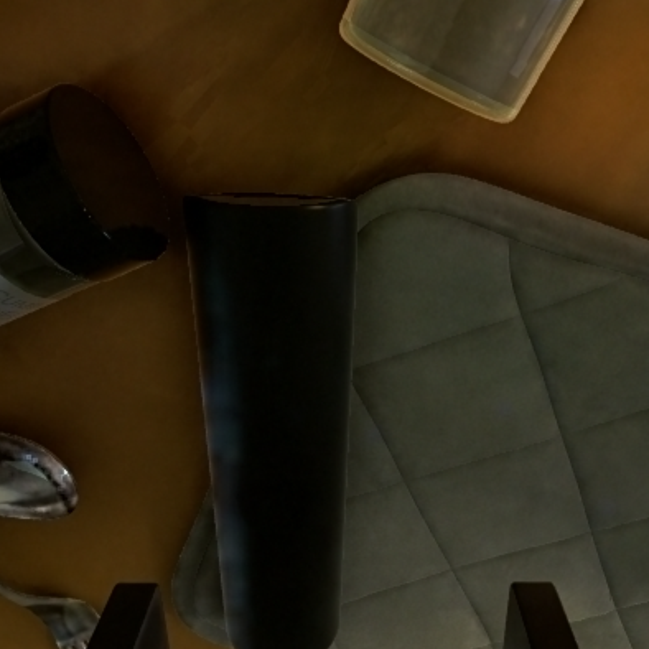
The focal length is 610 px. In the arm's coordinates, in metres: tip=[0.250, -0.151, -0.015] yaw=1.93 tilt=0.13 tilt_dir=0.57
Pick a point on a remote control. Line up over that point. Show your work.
Remote control: at (297, 453)
Where the gripper would land: (334, 388)
Offset right in the image ~ -0.011 m
Offset up in the image ~ -0.018 m
Image right, in the arm's axes = (cos(yaw), sin(yaw)) = (cos(1.93), sin(1.93)) = (-0.352, 0.936)
Image up, in the arm's axes = (-sin(yaw), cos(yaw)) = (-0.936, -0.352)
Move = offset right * image right + offset up * image up = -0.011 * (-0.352, 0.936) + (-0.018) * (-0.936, -0.352) = (0.021, -0.004) m
Goal = tip + move = (0.250, -0.151) + (0.021, -0.004) = (0.271, -0.155) m
Distance to move = sqrt(0.021**2 + (-0.004)**2) = 0.021 m
Lined up already (within 0.02 m)? 0.021 >= 0.02, so no
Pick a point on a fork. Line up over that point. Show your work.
Fork: at (83, 621)
Where the gripper would land: (334, 388)
Offset right in the image ~ -0.103 m
Offset up in the image ~ -0.128 m
Image right, in the arm's axes = (cos(yaw), sin(yaw)) = (cos(1.93), sin(1.93)) = (-0.352, 0.936)
Image up, in the arm's axes = (-sin(yaw), cos(yaw)) = (-0.936, -0.352)
Move = offset right * image right + offset up * image up = -0.103 * (-0.352, 0.936) + (-0.128) * (-0.936, -0.352) = (0.156, -0.051) m
Goal = tip + move = (0.250, -0.151) + (0.156, -0.051) = (0.406, -0.202) m
Distance to move = sqrt(0.156**2 + (-0.051)**2) = 0.164 m
Lined up already (within 0.02 m)? 0.164 >= 0.02, so no
